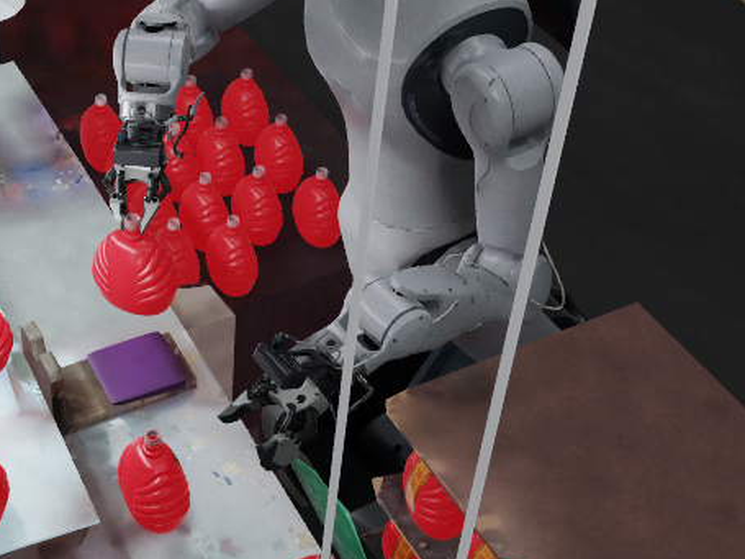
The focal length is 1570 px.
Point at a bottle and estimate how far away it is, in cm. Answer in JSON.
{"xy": [230, 253], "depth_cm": 301.5}
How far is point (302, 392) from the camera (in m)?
2.003
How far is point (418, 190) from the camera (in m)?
2.357
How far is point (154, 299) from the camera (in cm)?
230.6
